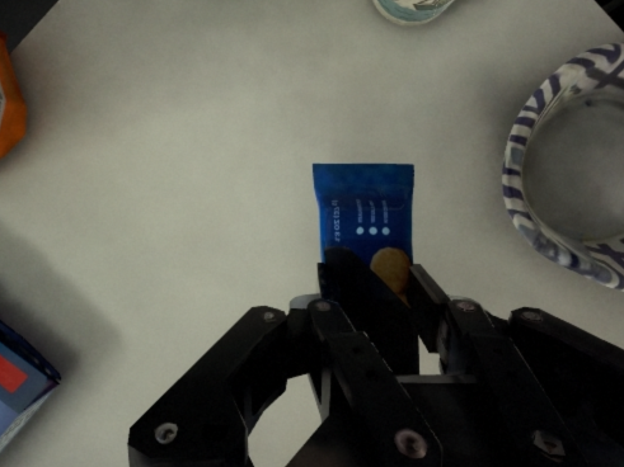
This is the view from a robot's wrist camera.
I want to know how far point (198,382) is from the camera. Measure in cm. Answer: 8.7
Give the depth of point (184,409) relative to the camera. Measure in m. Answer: 0.080
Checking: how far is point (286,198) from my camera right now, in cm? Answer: 26.3
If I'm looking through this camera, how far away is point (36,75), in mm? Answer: 251
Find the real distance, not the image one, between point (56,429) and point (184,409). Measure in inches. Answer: 11.7
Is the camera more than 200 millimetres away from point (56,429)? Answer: Yes.
